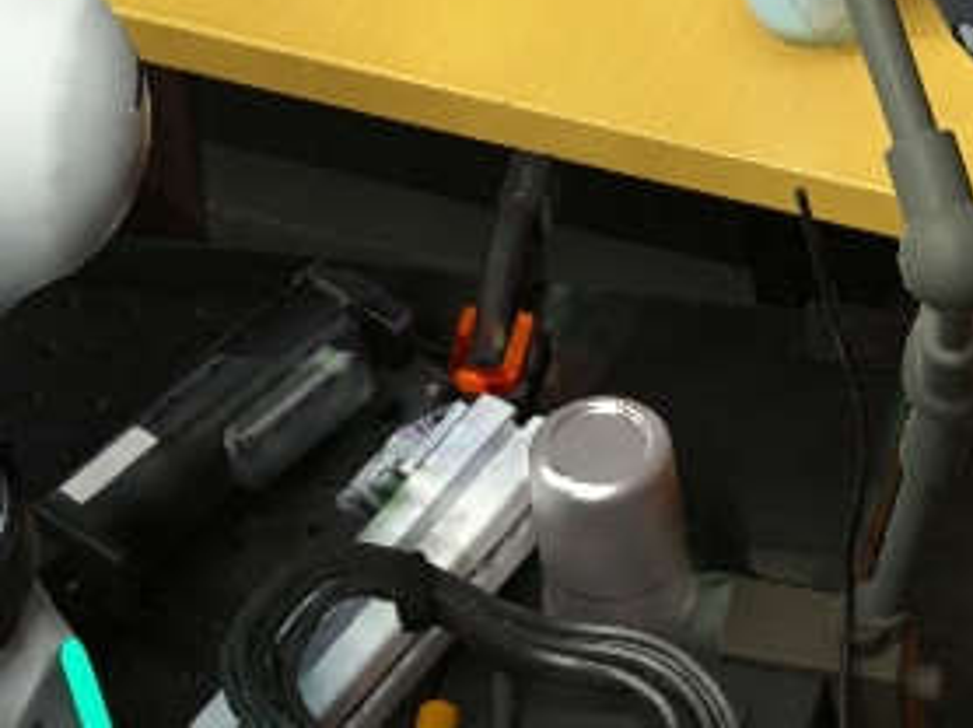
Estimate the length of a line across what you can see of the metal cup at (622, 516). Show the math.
Real size ≈ 5.4 cm
Opposite edges: (536, 526), (682, 510)
Size in pixels = √((682 − 536)² + (526 − 510)²) = 147 px
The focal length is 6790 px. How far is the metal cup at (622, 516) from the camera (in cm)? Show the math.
Depth = focal length × real size / size in pixels = 6790 × 5.4 / 147 = 249.4 cm
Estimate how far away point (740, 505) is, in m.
2.58
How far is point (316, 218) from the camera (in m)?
3.93
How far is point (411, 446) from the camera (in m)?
2.58
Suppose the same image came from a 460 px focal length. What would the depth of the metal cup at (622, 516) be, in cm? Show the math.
Depth = focal length × real size / size in pixels = 460 × 5.4 / 147 = 16.9 cm
